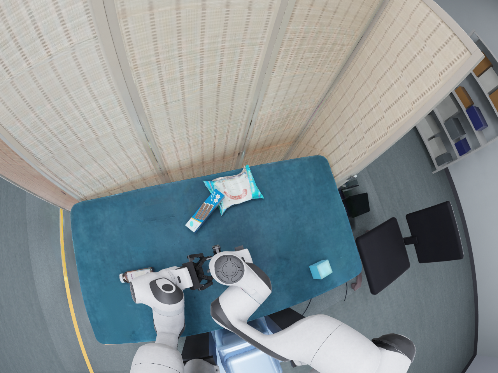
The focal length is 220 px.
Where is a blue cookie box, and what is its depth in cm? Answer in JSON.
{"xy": [193, 225], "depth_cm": 87.9}
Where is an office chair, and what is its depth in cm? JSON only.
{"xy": [442, 227], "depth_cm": 106.0}
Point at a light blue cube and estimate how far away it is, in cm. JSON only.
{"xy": [321, 269], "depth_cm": 88.9}
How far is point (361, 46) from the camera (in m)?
0.76
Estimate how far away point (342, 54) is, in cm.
81.6
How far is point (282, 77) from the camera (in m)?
0.81
